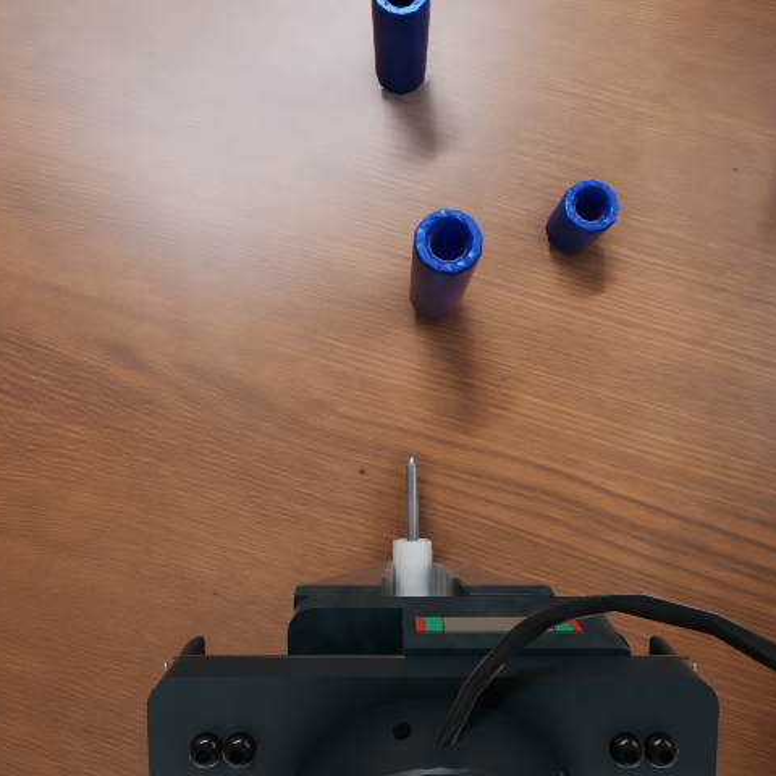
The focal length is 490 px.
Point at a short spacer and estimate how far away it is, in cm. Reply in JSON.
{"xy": [565, 230], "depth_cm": 19.5}
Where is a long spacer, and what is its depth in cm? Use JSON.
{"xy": [437, 265], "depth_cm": 15.2}
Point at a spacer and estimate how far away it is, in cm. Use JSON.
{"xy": [401, 23], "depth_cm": 18.1}
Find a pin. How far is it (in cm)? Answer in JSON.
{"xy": [413, 547], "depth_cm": 18.2}
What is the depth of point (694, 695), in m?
0.087
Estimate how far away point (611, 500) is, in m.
0.201
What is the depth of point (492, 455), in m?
0.204
